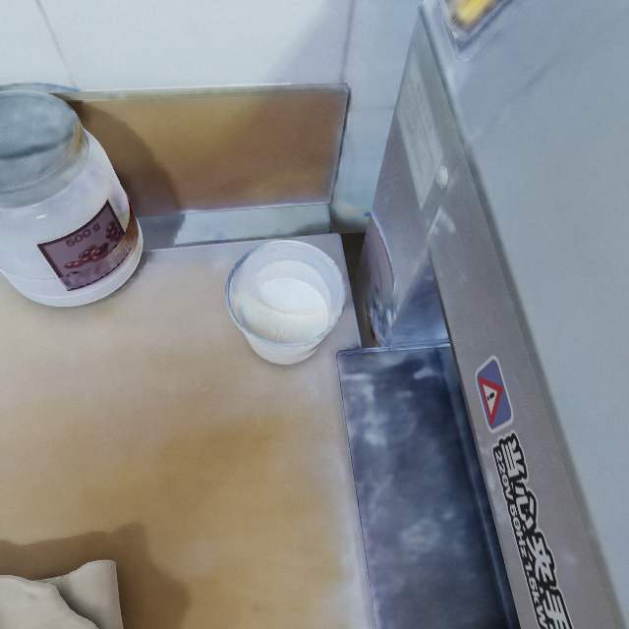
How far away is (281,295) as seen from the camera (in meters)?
0.519

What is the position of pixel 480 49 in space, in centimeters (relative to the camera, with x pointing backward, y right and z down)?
(-30.1, 9.7, -15.5)

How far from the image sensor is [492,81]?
0.289 meters

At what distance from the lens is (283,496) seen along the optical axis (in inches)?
18.65

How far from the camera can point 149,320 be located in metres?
0.538

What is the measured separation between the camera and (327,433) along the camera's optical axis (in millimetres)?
500

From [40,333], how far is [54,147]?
7.91 inches

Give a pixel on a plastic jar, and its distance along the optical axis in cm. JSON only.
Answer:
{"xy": [64, 266], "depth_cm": 46.9}

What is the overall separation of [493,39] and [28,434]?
49.6 cm

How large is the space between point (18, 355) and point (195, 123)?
291mm

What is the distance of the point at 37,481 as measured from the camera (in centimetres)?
46.6

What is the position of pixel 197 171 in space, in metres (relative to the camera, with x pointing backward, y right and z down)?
(-0.572, -0.131, -0.159)

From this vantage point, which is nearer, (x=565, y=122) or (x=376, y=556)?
(x=565, y=122)

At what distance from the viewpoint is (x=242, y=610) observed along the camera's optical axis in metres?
0.434

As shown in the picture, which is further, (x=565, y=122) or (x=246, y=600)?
(x=246, y=600)

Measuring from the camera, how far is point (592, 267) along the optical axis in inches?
8.83

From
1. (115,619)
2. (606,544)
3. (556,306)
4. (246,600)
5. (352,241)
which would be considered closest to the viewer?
(606,544)

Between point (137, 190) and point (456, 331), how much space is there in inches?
16.48
